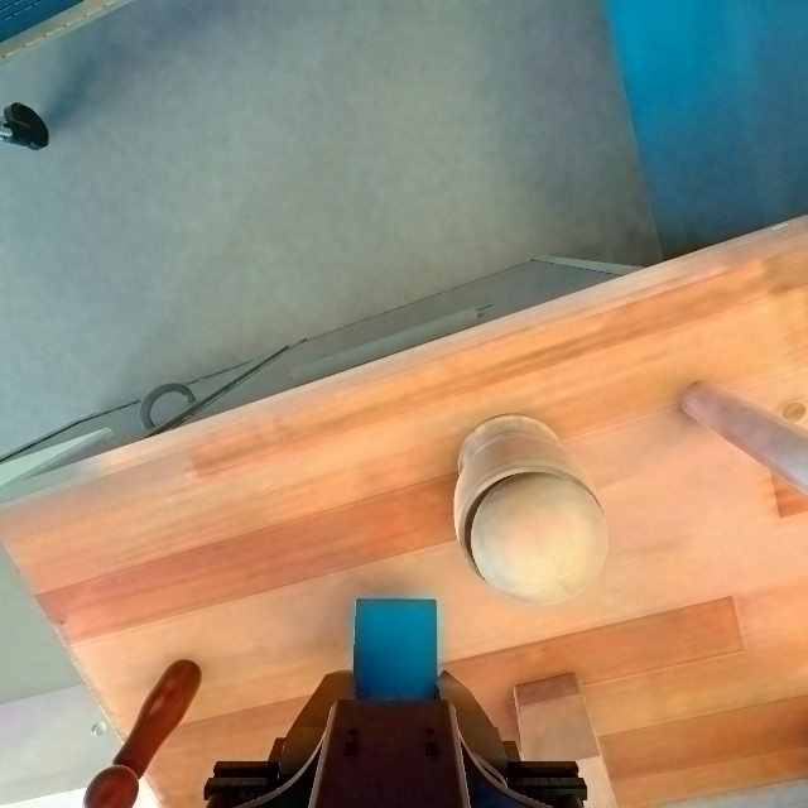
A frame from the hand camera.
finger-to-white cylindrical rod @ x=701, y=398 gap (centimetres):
15
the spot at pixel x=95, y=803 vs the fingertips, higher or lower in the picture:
lower
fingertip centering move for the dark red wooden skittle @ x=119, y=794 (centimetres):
left 10; down 4
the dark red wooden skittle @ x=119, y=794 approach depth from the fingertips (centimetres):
1
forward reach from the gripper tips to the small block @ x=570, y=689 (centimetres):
5
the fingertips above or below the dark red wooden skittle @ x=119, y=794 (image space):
above
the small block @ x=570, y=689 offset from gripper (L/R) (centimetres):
right 8
